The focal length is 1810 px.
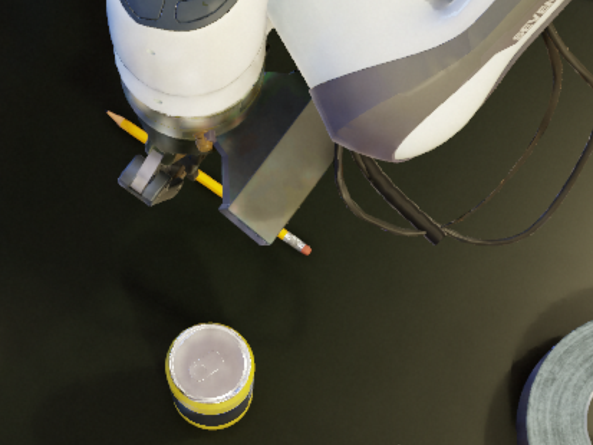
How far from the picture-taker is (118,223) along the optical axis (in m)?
1.330

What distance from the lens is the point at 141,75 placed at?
98.8cm

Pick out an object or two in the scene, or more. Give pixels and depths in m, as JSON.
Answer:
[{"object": "yellow drink can", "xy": [221, 355], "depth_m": 1.168}]

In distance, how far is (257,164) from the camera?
3.537 feet

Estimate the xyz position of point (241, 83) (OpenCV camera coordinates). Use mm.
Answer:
(-31, -79, 1033)

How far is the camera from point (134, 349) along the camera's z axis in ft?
4.299

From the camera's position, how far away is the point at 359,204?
4.395ft

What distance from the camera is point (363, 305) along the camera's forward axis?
1323mm

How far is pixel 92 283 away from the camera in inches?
51.96

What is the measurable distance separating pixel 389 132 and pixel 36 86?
46.2cm

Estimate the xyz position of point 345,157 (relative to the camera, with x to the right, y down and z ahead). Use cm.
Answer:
(3.6, -4.9, 134.7)

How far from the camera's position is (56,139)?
4.404ft

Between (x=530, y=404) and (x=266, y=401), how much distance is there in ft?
0.620
